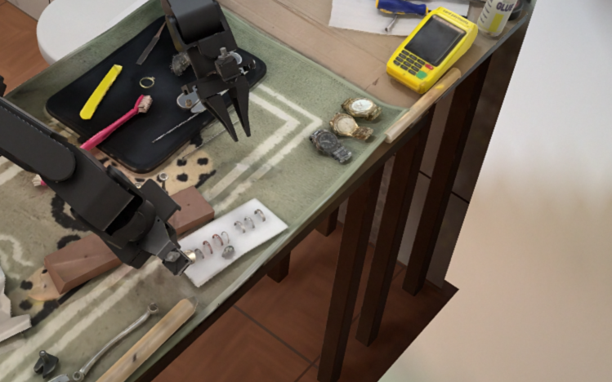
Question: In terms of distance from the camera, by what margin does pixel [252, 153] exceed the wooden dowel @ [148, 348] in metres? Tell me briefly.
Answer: Looks like 0.27 m.

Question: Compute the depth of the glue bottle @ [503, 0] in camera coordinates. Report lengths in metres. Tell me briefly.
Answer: Looks like 1.68 m.

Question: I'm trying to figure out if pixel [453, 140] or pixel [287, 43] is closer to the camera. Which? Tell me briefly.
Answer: Pixel [287, 43].

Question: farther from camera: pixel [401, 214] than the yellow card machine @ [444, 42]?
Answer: Yes

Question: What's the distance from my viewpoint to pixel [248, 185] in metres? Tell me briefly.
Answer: It's roughly 1.50 m from the lens.

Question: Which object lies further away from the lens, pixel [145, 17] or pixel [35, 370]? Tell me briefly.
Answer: Looks like pixel [145, 17].

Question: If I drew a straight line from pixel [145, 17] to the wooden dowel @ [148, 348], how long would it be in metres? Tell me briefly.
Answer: That's roughly 0.67 m.

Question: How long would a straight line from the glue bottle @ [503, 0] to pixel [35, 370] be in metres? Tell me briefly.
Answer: Straight line: 0.96 m.

